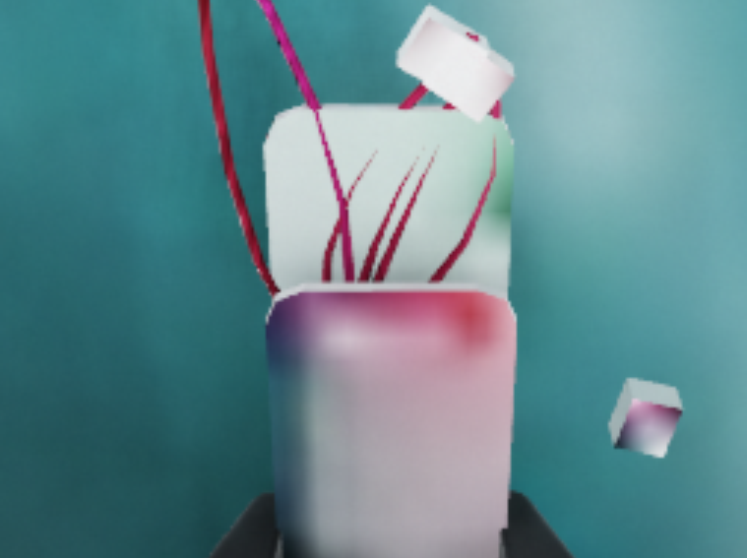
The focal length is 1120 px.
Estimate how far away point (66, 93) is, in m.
0.11
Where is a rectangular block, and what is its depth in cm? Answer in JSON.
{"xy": [376, 476], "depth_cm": 9.1}
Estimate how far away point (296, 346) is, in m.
0.09
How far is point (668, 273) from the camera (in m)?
0.12
